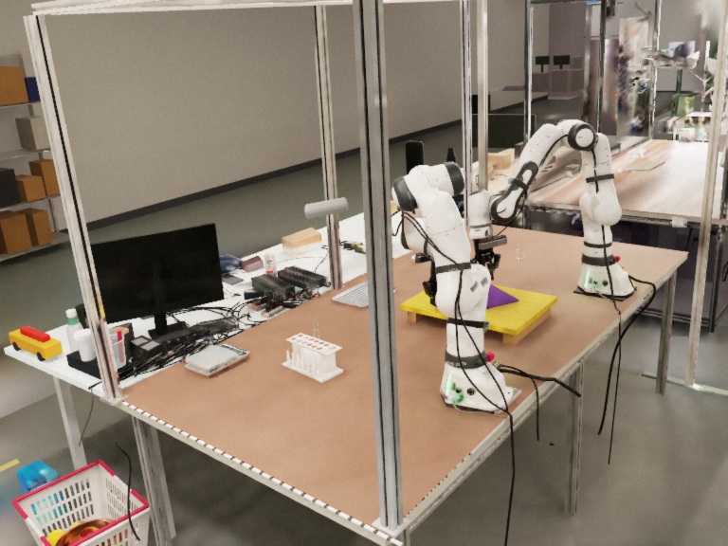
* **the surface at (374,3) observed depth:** 1.25 m
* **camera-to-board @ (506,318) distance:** 2.56 m
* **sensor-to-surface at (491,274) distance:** 2.87 m
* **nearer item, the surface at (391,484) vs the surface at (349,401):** The surface at (391,484)
